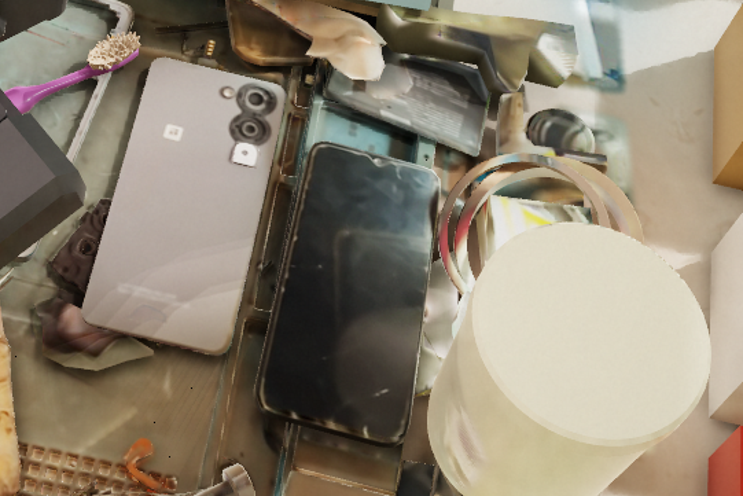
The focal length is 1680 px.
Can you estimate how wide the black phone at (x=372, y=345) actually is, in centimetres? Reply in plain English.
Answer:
Just about 7.2 cm.
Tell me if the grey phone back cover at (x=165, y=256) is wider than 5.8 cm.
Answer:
Yes.
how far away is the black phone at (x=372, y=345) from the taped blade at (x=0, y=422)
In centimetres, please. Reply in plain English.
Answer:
Estimated: 17.6 cm.
